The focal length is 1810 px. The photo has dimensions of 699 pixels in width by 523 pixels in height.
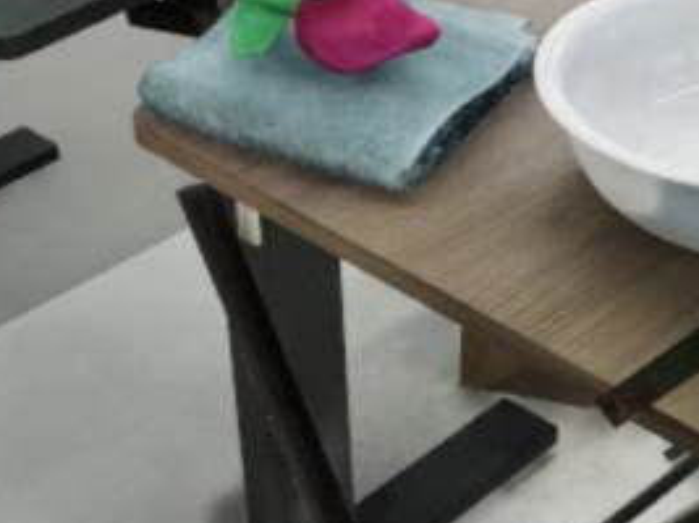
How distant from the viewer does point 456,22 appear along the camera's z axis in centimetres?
101.9

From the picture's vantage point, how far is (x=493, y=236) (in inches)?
34.69

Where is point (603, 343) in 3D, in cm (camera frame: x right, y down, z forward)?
(11.4, 3.7, 80.8)

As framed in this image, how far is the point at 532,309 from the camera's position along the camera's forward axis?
2.727 feet

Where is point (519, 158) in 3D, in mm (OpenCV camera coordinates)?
(88, -54, 939)

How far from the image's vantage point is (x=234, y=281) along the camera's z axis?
0.979 meters

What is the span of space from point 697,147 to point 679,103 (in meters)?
0.030

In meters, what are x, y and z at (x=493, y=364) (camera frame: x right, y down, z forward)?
(0.147, 0.105, 1.843)

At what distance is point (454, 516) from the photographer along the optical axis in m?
1.696

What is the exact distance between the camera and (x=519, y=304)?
32.87 inches

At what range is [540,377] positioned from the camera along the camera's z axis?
183.4cm

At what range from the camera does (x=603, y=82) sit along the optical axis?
3.031 feet

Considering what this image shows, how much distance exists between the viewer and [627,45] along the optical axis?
93.1cm
